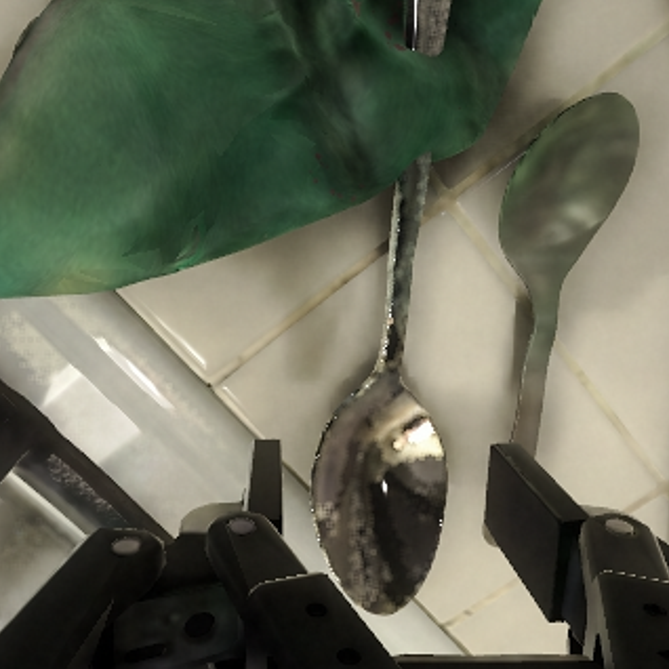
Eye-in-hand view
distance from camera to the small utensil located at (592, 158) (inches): 6
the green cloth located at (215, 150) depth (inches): 5
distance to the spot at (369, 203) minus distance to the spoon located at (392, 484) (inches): -1
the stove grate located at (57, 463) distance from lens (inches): 8
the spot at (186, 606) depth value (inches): 4
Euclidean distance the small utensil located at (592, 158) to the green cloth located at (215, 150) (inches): 4
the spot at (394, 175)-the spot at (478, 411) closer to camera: spot at (394, 175)
